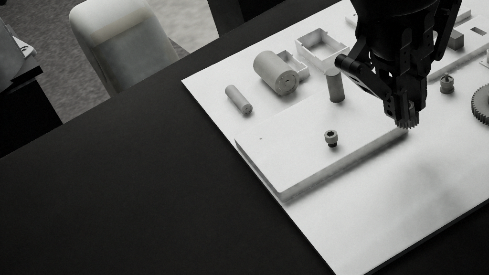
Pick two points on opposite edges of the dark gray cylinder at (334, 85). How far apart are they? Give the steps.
True span ≈ 3.9 cm
Opposite edges: (331, 67), (338, 102)
Apparent span = √((338 − 331)² + (102 − 67)²) = 36 px
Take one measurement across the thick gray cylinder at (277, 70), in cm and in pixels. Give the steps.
True span ≈ 3.2 cm
Opposite edges: (266, 83), (285, 62)
Apparent span = √((285 − 266)² + (83 − 62)²) = 28 px
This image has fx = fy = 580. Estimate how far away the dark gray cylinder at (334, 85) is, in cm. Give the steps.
Depth = focal length × true span / apparent span = 580 × 3.9 / 36 = 62.8 cm
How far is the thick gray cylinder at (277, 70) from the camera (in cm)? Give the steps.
Depth = focal length × true span / apparent span = 580 × 3.2 / 28 = 66.3 cm
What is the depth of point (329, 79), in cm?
60.1
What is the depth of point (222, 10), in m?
1.089
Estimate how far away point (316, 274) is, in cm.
49.1
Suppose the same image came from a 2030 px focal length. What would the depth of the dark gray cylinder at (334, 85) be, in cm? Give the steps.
Depth = focal length × true span / apparent span = 2030 × 3.9 / 36 = 219.9 cm
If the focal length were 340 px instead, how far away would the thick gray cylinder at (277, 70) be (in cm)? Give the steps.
Depth = focal length × true span / apparent span = 340 × 3.2 / 28 = 38.9 cm
